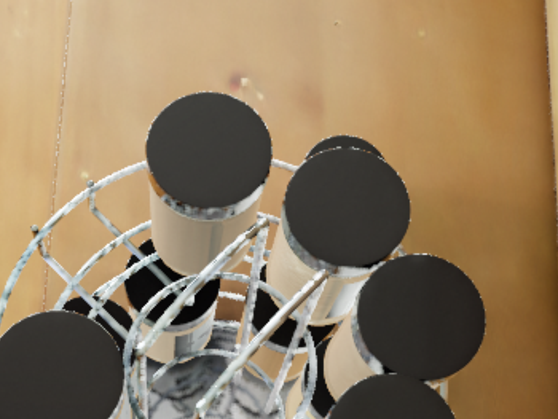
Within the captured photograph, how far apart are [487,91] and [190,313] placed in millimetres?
269

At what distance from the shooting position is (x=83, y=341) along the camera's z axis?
0.345m

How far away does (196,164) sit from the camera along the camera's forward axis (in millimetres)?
370

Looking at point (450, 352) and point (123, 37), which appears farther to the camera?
point (123, 37)

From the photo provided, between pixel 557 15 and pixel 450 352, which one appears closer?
pixel 450 352

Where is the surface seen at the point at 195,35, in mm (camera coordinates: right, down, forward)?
(-51, -106, 653)

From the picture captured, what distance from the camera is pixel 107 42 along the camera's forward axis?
0.647 metres

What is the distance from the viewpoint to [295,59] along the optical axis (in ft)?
2.144

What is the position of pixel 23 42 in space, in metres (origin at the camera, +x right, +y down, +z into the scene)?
(-0.153, -0.100, 0.642)

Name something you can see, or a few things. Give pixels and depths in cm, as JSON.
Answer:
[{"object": "spice rack", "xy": [212, 389], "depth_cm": 32.2}]

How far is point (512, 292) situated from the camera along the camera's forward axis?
0.614 metres

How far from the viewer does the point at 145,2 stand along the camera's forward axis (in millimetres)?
658

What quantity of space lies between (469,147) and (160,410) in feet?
0.794

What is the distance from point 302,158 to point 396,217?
0.264 m

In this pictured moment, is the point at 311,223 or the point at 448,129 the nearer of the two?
the point at 311,223

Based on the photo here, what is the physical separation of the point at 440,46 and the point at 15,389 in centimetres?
40.8

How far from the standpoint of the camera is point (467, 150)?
0.643 meters

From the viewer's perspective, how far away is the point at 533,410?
23.28 inches
